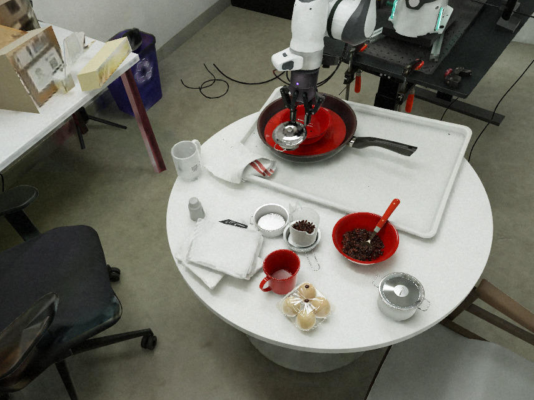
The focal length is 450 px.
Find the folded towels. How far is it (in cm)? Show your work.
Position in the image: (214, 242)
Edge pixels: (192, 238), (254, 256)
Size in pixels = sqrt((254 - 192)^2 + (256 - 238)^2) = 65 px
Physical size: about 17.1 cm
Depth = focal length * physical size / size in pixels = 450 * 17.1 / 65 = 118.4 cm
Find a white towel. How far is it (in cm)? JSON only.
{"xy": [229, 160], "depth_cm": 138.6}
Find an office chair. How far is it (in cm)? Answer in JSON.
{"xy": [21, 306], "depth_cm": 149.6}
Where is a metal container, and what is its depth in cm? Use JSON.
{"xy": [274, 220], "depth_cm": 127.8}
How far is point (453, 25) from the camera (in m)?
1.540
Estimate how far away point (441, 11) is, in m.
1.398
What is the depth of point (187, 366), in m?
1.807
